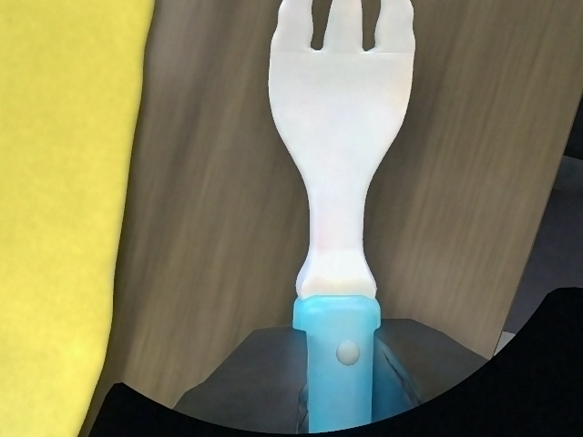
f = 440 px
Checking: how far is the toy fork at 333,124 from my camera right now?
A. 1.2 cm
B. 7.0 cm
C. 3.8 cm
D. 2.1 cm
B. 7.0 cm
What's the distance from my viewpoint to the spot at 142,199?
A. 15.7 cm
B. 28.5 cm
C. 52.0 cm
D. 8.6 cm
D. 8.6 cm
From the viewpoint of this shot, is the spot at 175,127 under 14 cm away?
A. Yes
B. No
A. Yes
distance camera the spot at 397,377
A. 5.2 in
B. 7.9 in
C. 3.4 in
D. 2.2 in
D. 2.2 in
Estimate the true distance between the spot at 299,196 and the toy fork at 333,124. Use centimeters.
1.9 cm
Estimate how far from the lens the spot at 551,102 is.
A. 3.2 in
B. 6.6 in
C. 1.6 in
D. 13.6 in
A. 3.2 in
